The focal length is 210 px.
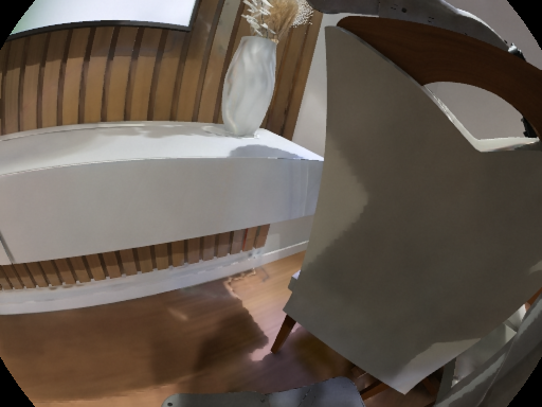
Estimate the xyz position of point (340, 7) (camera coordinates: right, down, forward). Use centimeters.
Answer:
(14.4, -40.6, 29.8)

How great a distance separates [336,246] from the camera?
0.401m

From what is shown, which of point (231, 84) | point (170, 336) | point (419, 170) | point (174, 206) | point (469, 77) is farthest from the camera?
point (170, 336)

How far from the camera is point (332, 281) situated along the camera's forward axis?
1.414 ft

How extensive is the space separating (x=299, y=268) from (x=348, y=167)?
100.5 centimetres

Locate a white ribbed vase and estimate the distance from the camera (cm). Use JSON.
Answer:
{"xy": [253, 68], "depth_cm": 42.1}

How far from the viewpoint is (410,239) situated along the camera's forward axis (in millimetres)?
281

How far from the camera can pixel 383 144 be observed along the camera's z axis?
0.253 meters

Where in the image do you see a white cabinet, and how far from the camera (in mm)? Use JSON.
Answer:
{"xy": [172, 201], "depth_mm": 310}

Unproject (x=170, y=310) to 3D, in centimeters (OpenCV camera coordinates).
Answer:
(-43.3, 46.1, 78.1)

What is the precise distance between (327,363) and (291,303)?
471 mm

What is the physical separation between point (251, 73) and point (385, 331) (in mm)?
640

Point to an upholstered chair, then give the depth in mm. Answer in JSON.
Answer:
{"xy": [454, 230], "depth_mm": 220}

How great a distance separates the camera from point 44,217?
18.3 centimetres

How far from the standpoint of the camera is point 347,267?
1.297 feet

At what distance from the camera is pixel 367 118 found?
24.9 centimetres

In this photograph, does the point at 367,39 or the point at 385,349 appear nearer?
the point at 367,39

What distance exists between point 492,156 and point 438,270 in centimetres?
19.6

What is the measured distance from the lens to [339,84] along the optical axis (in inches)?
9.77

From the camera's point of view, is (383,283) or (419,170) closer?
(419,170)
